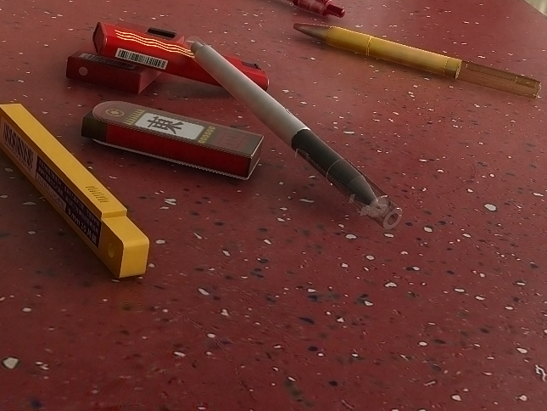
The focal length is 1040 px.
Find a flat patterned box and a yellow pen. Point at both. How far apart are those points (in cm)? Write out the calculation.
Flat patterned box: pixel (110, 124), depth ≈ 38.8 cm
Yellow pen: pixel (421, 62), depth ≈ 55.0 cm
Offset across the image ≈ 15.1 cm
Depth offset = 55.0 - 38.8 = 16.2 cm
Straight-line distance = √(offset across the image² + depth offset²) = √(15.1² + 16.2²) = 22.1 cm
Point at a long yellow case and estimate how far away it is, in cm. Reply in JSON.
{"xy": [13, 135], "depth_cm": 36.3}
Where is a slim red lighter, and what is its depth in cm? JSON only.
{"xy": [185, 67], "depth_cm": 45.3}
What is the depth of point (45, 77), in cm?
45.2
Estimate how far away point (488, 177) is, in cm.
42.6
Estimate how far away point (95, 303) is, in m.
0.290
